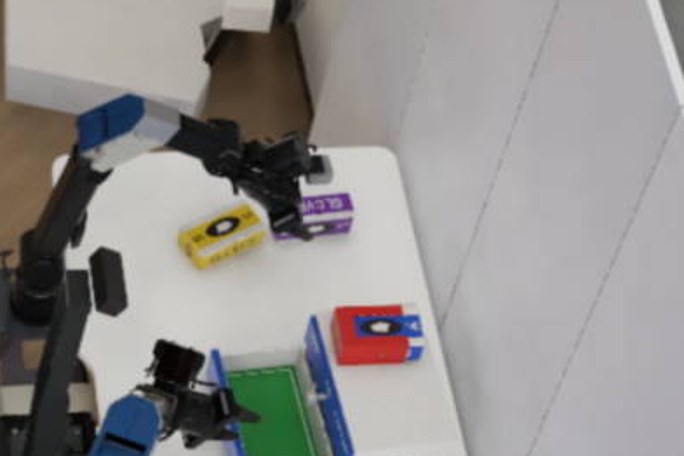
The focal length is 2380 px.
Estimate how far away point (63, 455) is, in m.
3.775
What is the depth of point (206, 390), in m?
3.779
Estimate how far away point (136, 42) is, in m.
5.067
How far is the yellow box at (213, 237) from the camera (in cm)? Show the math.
True size ≈ 13.5 cm
Opposite edges: (184, 251), (258, 217)
Size in pixels = √((258 - 184)² + (251 - 217)²) = 81 px
Distance = focal length · true size / size in pixels = 2380 · 13.5 / 81 = 396.7 cm
